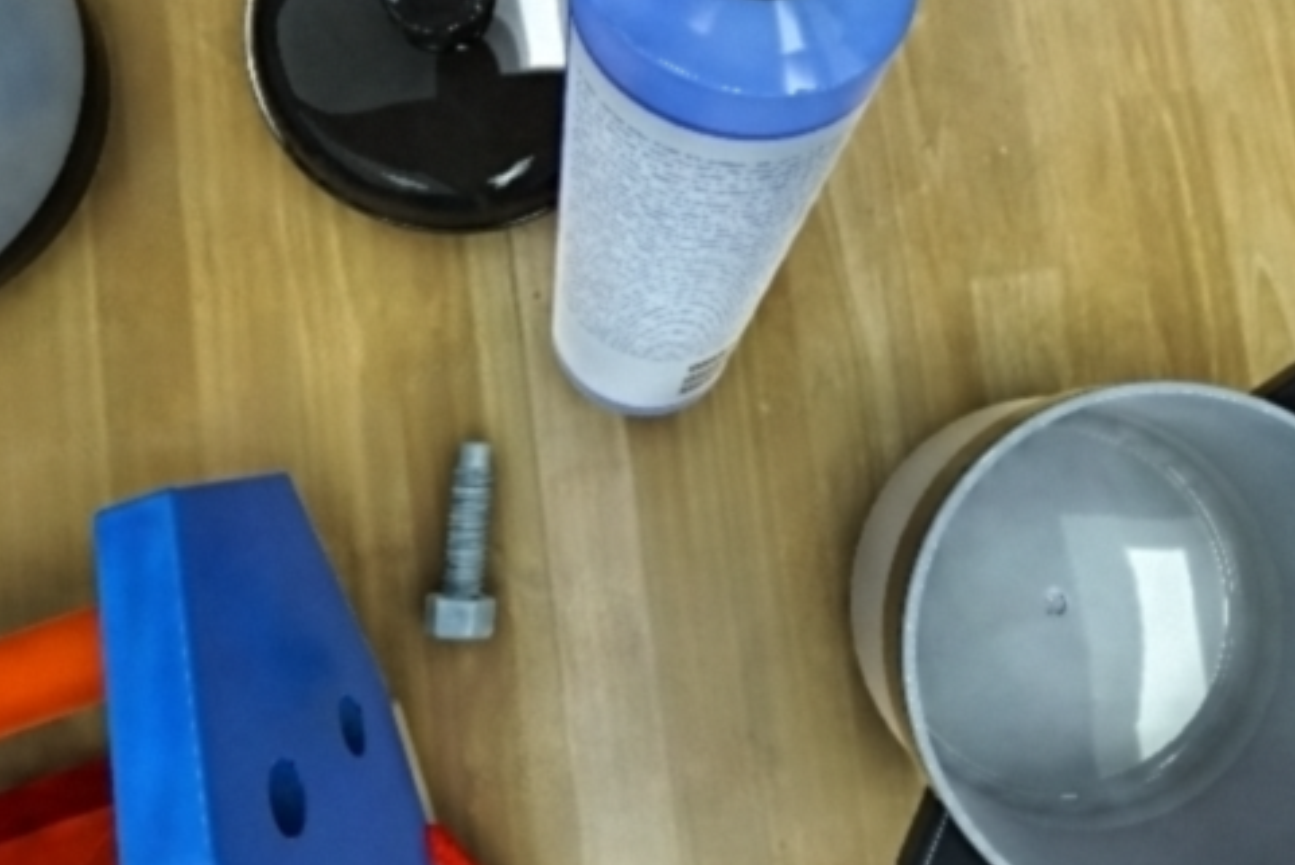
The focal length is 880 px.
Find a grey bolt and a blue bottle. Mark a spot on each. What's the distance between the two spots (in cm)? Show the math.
Grey bolt: pixel (475, 621), depth ≈ 23.5 cm
Blue bottle: pixel (752, 84), depth ≈ 11.7 cm
Offset across the image ≈ 12.4 cm
Depth offset = 23.5 - 11.7 = 11.8 cm
Straight-line distance = √(offset across the image² + depth offset²) = √(12.4² + 11.8²) = 17.1 cm
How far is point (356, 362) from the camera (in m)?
0.257
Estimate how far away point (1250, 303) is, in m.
0.267
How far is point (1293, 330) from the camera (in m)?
0.266
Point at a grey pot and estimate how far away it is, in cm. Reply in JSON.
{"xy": [1037, 586], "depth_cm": 25.4}
